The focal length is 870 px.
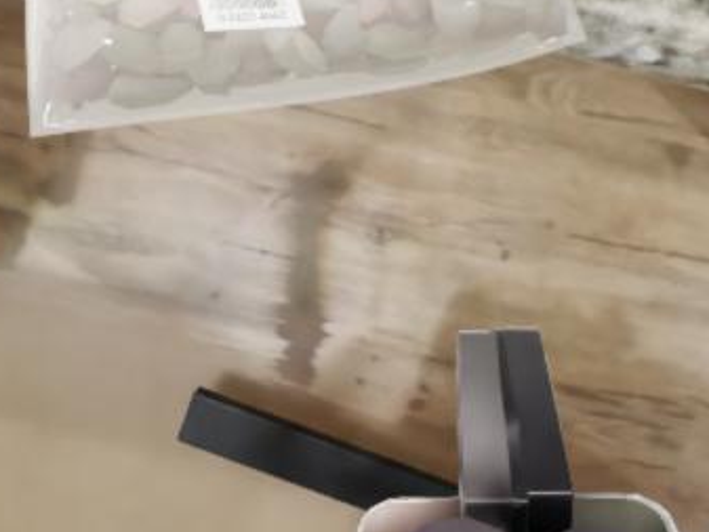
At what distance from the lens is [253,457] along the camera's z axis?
1185mm

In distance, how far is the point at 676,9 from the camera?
0.863ft

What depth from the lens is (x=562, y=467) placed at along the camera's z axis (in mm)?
93

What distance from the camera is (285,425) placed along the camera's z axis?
117.1 centimetres

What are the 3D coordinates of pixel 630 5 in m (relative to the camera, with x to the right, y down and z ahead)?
(0.085, -0.080, 0.265)

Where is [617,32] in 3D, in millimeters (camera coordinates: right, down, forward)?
(83, -73, 270)

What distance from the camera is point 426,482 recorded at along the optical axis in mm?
1168

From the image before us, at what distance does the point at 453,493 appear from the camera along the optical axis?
3.830 feet

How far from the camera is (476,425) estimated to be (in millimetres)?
100

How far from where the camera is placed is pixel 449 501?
0.316ft

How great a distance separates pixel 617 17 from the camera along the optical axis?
267 millimetres
